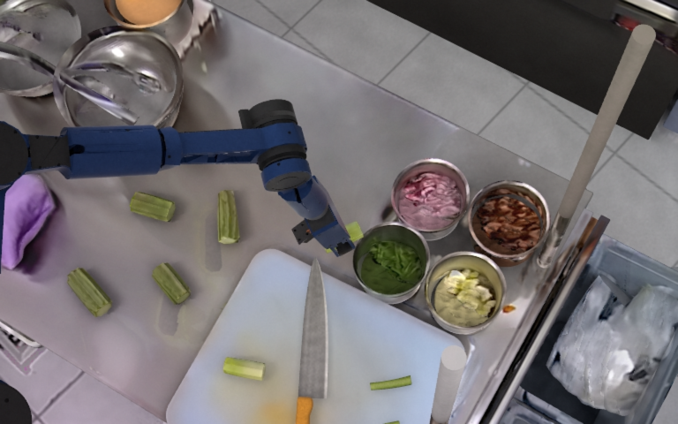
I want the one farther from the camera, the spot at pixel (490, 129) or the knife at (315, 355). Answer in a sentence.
The spot at pixel (490, 129) is the more distant one.
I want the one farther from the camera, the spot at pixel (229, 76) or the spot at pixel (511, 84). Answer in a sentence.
The spot at pixel (511, 84) is the more distant one.
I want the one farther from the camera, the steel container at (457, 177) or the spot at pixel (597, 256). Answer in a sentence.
The spot at pixel (597, 256) is the more distant one.
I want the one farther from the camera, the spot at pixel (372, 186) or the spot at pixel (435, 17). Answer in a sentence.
The spot at pixel (435, 17) is the more distant one.
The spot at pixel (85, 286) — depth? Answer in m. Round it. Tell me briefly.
1.7 meters.
